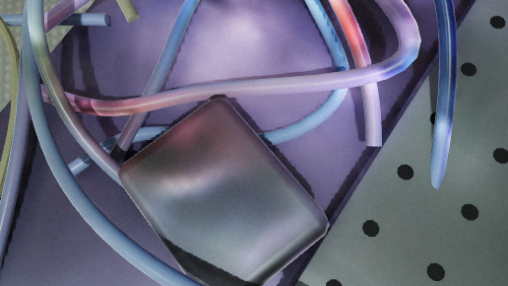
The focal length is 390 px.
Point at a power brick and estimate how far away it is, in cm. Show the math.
Location: (199, 186)
Edge pixels: (165, 133), (278, 272)
Apparent size = √((278 − 165)² + (272 − 133)²) = 179 px
True size ≈ 6.1 cm
Distance = focal length × true size / apparent size = 390 × 6.1 / 179 = 13.3 cm
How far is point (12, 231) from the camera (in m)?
0.17
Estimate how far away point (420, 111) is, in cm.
15.6
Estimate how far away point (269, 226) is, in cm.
13.1
